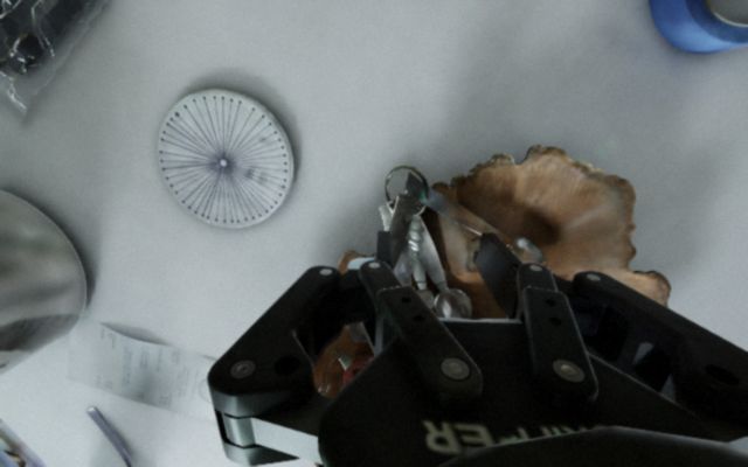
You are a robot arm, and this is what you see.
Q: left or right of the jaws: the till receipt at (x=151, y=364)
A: left
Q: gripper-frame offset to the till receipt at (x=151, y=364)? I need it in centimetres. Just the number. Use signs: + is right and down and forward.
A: [-24.8, 16.4, 7.5]
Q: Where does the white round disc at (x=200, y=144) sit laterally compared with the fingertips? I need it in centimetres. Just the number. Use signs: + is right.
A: -16.3
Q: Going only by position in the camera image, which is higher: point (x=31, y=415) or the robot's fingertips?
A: the robot's fingertips
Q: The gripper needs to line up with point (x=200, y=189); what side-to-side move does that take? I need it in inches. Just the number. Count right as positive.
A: -6.6
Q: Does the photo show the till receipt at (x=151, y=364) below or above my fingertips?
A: below
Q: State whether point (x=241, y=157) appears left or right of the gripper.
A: left
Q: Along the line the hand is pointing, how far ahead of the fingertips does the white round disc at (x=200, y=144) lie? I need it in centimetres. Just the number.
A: 8.8
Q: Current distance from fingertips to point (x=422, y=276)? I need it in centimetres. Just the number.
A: 6.9
